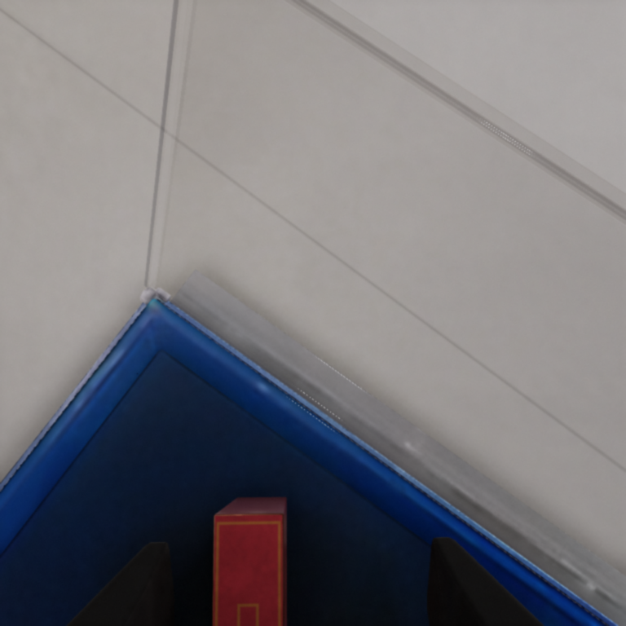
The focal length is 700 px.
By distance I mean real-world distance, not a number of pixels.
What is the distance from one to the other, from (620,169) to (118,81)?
132 millimetres

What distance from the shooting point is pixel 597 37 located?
0.19 m

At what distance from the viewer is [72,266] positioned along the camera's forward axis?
17.2 cm

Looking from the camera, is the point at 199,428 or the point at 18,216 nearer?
the point at 199,428

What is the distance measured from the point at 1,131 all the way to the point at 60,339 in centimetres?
5.7

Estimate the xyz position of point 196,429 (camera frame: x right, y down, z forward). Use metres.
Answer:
(-0.025, 0.025, 0.148)

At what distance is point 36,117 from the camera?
0.588 ft

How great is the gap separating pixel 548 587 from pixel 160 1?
171mm

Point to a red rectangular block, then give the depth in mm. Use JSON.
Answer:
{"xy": [260, 535], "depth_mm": 102}

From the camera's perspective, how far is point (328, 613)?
0.463 ft

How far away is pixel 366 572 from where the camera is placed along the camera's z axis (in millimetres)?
143

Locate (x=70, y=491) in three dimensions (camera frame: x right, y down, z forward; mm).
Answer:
(-50, 37, 144)

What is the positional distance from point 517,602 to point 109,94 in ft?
0.51

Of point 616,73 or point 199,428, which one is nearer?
point 199,428

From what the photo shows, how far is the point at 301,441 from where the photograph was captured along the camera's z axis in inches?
5.81

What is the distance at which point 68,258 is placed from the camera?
172 millimetres

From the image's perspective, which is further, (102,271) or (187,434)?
(102,271)

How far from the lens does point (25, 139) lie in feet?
0.58
